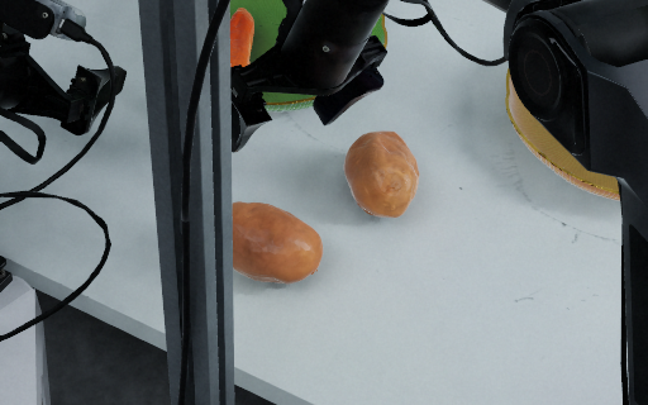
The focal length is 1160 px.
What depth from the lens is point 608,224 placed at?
1057 millimetres

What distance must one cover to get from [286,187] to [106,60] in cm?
28.0

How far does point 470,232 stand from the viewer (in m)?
1.042

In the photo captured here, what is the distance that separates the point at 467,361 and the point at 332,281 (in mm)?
136

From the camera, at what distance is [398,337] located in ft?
3.135

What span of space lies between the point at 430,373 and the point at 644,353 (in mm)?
301

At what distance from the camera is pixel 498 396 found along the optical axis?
3.016 ft

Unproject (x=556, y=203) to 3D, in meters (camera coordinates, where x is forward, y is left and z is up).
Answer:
(1.073, -0.215, -0.001)

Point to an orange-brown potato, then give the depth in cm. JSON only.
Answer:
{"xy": [267, 249], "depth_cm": 95.1}

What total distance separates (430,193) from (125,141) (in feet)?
0.960

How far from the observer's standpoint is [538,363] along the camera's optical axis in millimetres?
944

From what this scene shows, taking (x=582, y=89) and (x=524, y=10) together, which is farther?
(x=524, y=10)

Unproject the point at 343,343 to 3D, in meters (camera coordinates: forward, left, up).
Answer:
(0.948, -0.016, -0.115)

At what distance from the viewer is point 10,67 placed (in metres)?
0.895

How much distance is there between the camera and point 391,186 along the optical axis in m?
1.008

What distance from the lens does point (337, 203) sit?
3.474 ft

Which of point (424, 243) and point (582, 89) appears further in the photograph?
point (424, 243)

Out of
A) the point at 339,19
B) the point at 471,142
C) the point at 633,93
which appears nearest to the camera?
the point at 633,93
